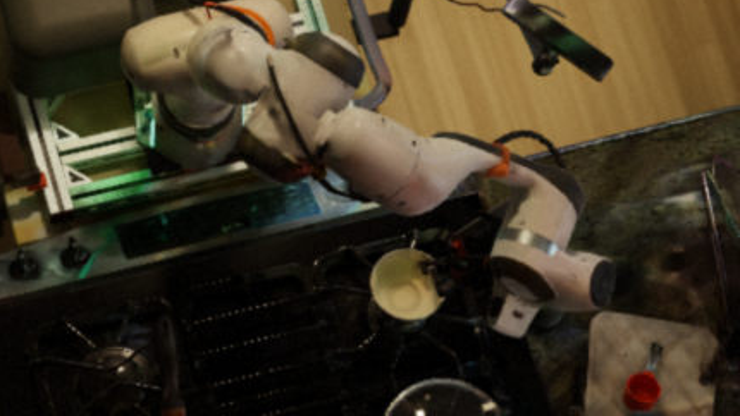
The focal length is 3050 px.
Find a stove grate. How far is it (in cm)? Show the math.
Location: (305, 275)
Edge pixels: (194, 374), (330, 334)
Apparent size = sqrt((330 - 194)**2 + (374 - 334)**2) = 142 px
Actual size ~ 21.3 cm
Distance = focal length * actual size / apparent size = 3050 * 21.3 / 142 = 457.5 cm
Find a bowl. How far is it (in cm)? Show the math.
Location: (403, 282)
Edge pixels: (397, 249), (413, 322)
Apparent size = sqrt((413 - 397)**2 + (322 - 249)**2) = 75 px
Actual size ~ 11.2 cm
Distance = focal length * actual size / apparent size = 3050 * 11.2 / 75 = 455.5 cm
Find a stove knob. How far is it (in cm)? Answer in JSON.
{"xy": [73, 256], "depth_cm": 458.9}
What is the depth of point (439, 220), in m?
4.670
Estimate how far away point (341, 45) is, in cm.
412.5
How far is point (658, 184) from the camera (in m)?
4.726
